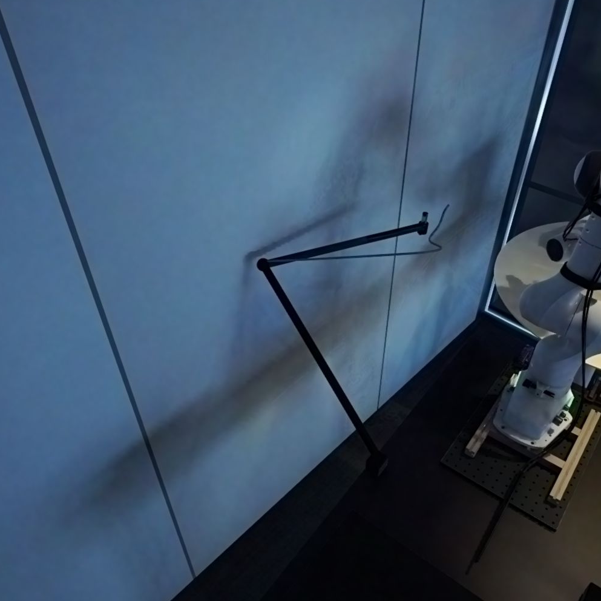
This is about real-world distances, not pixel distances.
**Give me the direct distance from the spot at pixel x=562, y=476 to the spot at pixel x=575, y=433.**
0.15 m

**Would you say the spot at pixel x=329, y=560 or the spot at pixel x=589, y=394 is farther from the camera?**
the spot at pixel x=589, y=394

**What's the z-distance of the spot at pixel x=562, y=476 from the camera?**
1.37 m

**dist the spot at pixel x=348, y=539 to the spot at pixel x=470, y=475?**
0.39 m

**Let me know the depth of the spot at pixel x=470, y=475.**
1.41 m

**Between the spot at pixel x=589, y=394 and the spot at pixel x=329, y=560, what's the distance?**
0.91 m

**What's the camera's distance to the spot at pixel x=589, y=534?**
1.30 m

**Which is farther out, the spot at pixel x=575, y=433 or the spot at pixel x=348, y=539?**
the spot at pixel x=575, y=433

